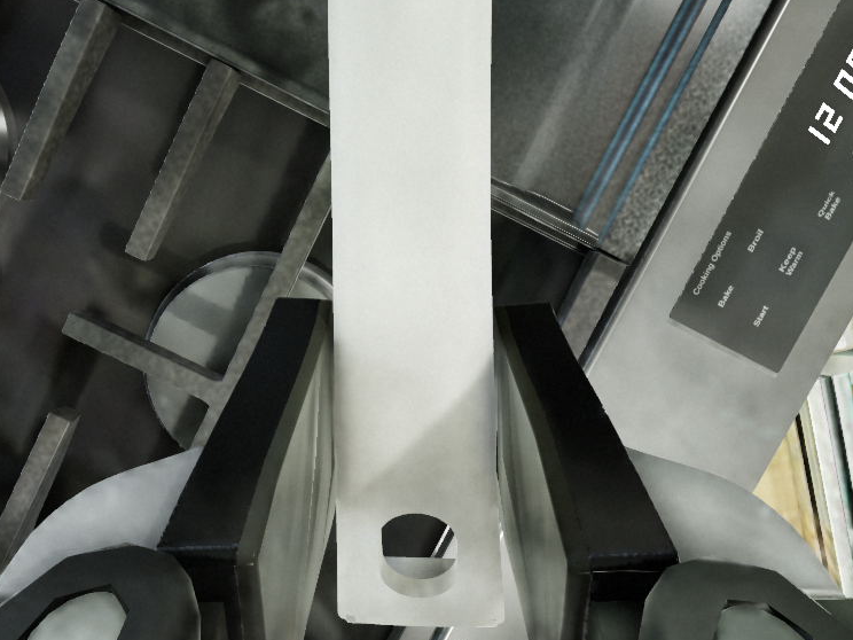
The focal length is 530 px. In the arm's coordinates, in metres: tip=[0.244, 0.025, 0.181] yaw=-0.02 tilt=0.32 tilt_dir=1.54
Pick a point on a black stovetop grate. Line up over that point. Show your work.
Black stovetop grate: at (39, 148)
Spot straight below the gripper: (414, 246)
Gap right in the picture ≈ -0.156 m
Gap up in the picture ≈ 0.045 m
Picture right, in the arm's axes = (cos(yaw), sin(yaw)) = (cos(-0.02), sin(-0.02)) = (1.000, -0.020)
Picture up, in the arm's axes = (-sin(yaw), cos(yaw)) = (0.020, 1.000)
Move = gap right × picture right + gap up × picture up = -0.156 × (1.000, -0.020) + 0.045 × (0.020, 1.000) = (-0.155, 0.048) m
Target = tip + move = (0.244, 0.025) + (-0.155, 0.048) = (0.089, 0.073) m
Length of the move = √((-0.155)² + 0.048²) = 0.162 m
Lined up before moving (within 0.02 m)? 0.162 ≥ 0.02, so no
